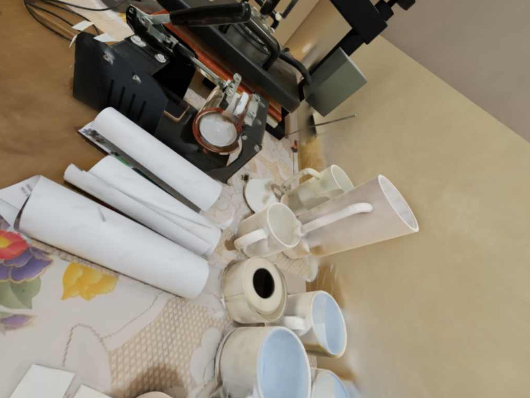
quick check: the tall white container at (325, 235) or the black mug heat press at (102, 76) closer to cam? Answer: the black mug heat press
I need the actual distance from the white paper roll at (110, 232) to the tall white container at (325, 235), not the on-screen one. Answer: 331 millimetres
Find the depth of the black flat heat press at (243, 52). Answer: 450 millimetres
